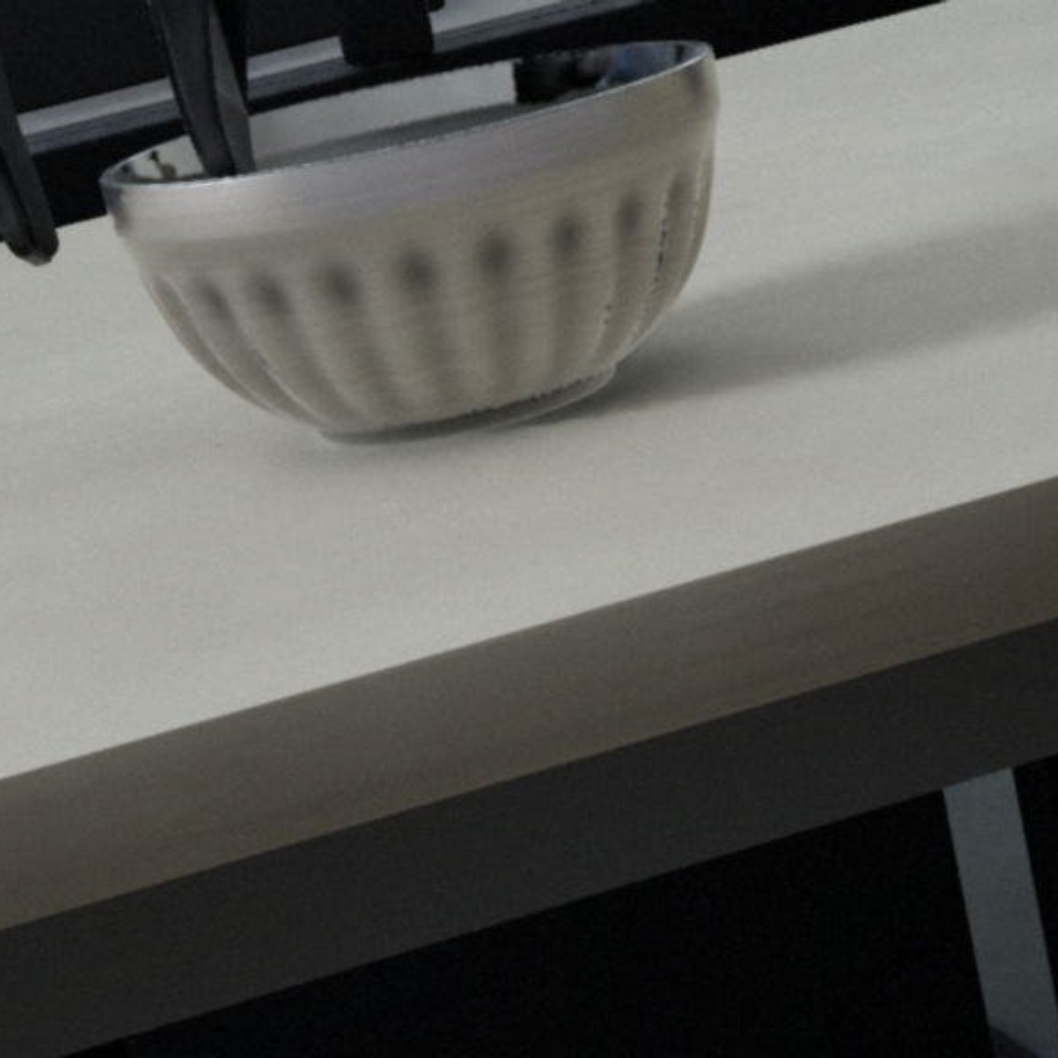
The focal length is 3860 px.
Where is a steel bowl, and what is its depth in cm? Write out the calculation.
Position in the image: (449, 201)
Edges: (161, 315), (710, 197)
Apparent span = √((710 - 161)² + (315 - 197)²) = 562 px
Actual span ≈ 12.0 cm
Depth = focal length · actual span / apparent span = 3860 · 12.0 / 562 = 82.4 cm
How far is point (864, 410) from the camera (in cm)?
76.4
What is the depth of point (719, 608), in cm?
66.4
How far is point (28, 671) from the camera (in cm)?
70.4
